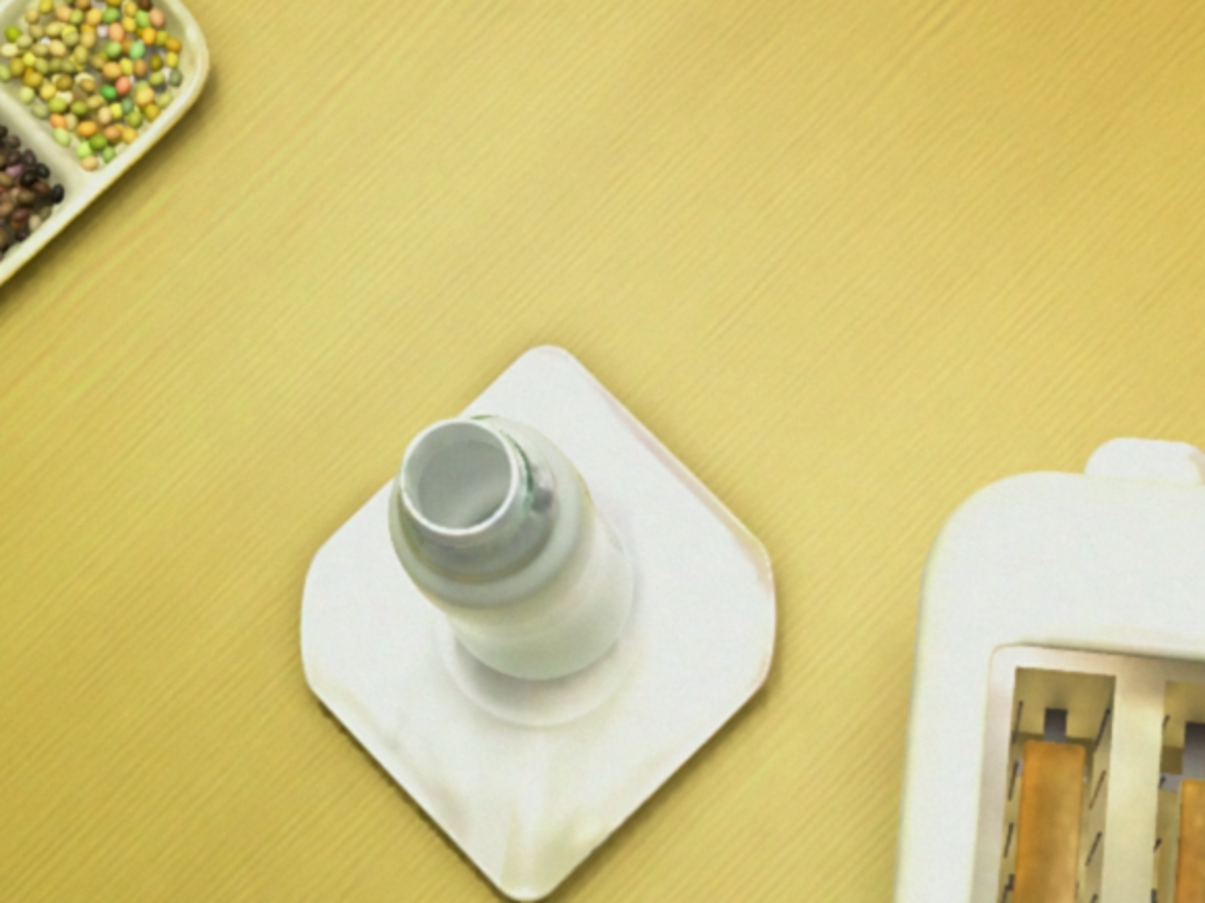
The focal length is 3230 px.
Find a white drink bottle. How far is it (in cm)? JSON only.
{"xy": [480, 501], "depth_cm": 109.2}
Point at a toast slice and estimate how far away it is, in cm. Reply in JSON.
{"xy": [1197, 831], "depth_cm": 89.1}
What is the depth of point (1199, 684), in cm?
92.9
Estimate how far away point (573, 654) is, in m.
1.074
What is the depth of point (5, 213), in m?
1.169
